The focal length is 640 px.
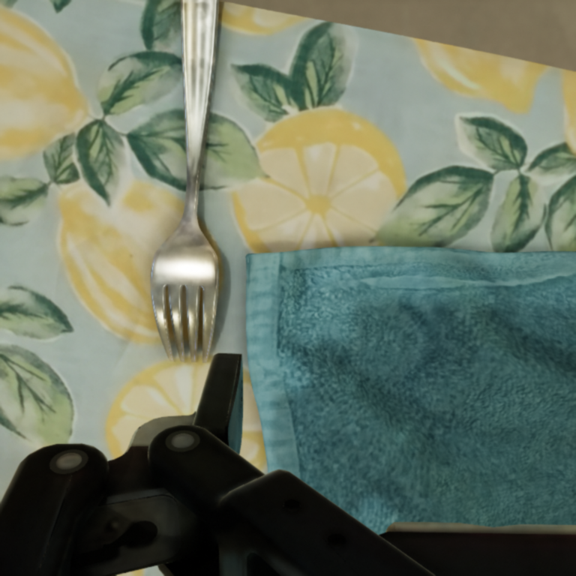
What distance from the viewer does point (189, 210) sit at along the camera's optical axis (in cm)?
28.2

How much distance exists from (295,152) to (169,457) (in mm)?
204

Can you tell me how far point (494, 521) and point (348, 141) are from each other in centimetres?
18.2

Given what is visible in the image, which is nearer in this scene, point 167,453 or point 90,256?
point 167,453

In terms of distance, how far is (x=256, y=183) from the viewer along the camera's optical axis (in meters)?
0.29

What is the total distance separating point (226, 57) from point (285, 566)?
0.25m

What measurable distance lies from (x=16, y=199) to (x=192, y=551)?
22.7 cm

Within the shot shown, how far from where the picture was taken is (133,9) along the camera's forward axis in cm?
29.0

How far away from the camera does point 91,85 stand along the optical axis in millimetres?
291

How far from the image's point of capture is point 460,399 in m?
0.28

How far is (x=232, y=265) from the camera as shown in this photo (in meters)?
0.29

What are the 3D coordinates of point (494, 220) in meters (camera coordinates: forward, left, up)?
(0.288, -0.093, 0.030)

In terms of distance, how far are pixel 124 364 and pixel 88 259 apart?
51 millimetres

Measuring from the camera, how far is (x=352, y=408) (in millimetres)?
281

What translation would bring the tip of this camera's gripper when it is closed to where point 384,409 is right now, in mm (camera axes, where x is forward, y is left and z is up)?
(111, -11, -32)

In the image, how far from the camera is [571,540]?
3.69 inches

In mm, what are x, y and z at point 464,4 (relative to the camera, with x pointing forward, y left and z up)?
(1020, -281, 450)

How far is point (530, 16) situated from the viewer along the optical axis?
3.336ft

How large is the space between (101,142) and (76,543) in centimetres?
22.1

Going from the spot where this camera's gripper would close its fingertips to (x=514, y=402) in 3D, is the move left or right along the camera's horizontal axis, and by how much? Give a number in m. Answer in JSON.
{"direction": "right", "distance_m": 0.067}

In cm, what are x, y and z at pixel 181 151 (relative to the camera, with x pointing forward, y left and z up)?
(29.2, 4.9, 6.2)

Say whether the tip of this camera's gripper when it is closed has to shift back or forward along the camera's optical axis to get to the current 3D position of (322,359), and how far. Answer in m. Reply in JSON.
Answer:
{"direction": "forward", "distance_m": 0.115}

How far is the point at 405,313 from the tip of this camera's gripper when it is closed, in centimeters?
11.8

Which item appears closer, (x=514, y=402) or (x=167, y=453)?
(x=167, y=453)
